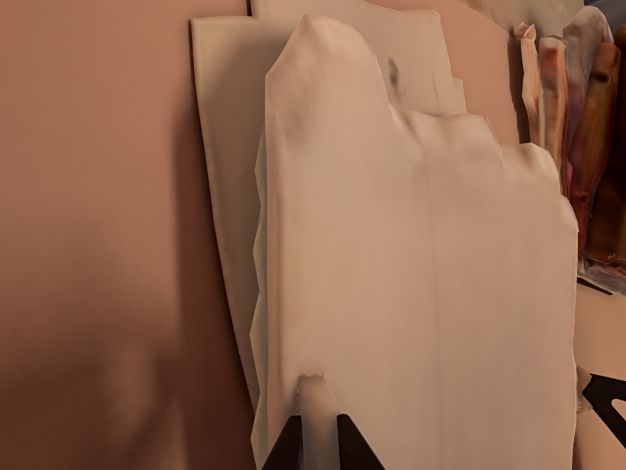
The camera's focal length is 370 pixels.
In this image, the depth of the folded mustard-brown garment @ (600,119) is roughly 13.6 inches.
The depth of the folded pale garment @ (560,111) is 14.3 inches.
The distance from the camera to point (429,363) comes out to 6.1 inches.
The range from the camera to point (294,407) is 3.9 inches.
Point (472,401) is at a depth of 6.8 inches.
The vector from the folded pale garment @ (560,111) to the folded mustard-brown garment @ (600,119) has a length of 1.4 inches.
The estimated distance from point (294,407) to point (233,8) is 6.8 inches.
